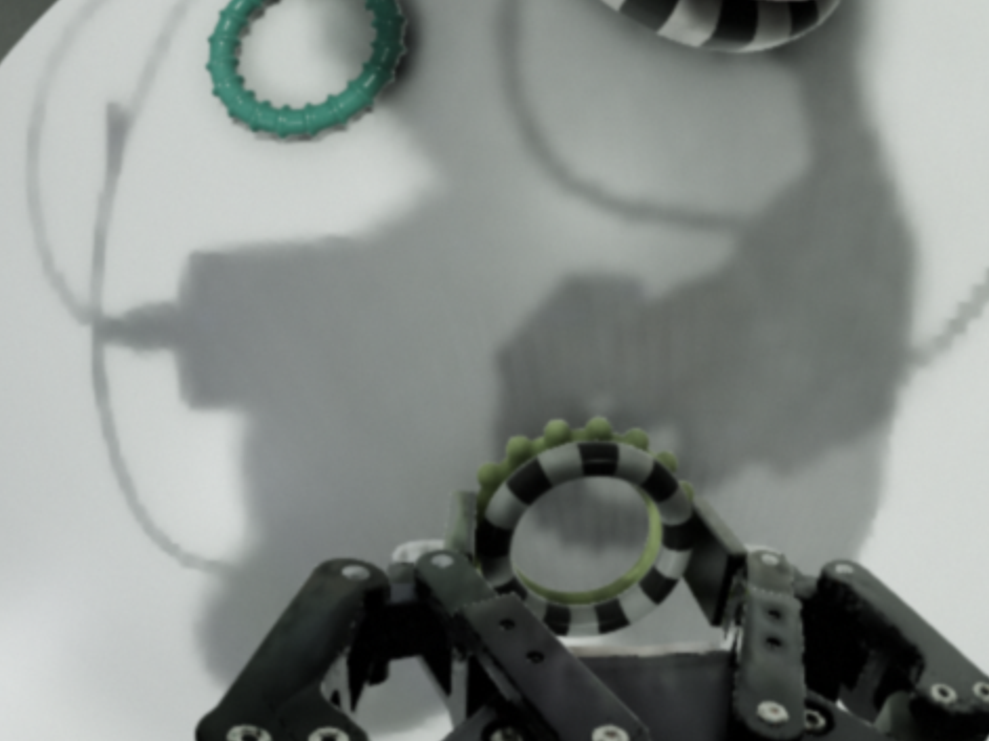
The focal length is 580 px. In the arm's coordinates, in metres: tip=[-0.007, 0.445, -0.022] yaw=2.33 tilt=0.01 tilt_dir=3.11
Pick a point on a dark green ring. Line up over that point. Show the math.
Dark green ring: at (223, 30)
Spot straight below the gripper: (567, 492)
Gap right in the picture ≈ -0.111 m
Gap up in the picture ≈ 0.148 m
Picture right, in the arm's axes = (cos(yaw), sin(yaw)) = (cos(2.33), sin(2.33)) = (-0.688, 0.725)
Picture up, in the arm's axes = (-sin(yaw), cos(yaw)) = (-0.725, -0.688)
Move = gap right × picture right + gap up × picture up = -0.111 × (-0.688, 0.725) + 0.148 × (-0.725, -0.688) = (-0.031, -0.182) m
Target = tip + move = (-0.007, 0.445) + (-0.031, -0.182) = (-0.038, 0.263) m
Distance to move = √((-0.031)² + (-0.182)²) = 0.185 m
Already lined up (within 0.02 m)? 0.185 ≥ 0.02, so no
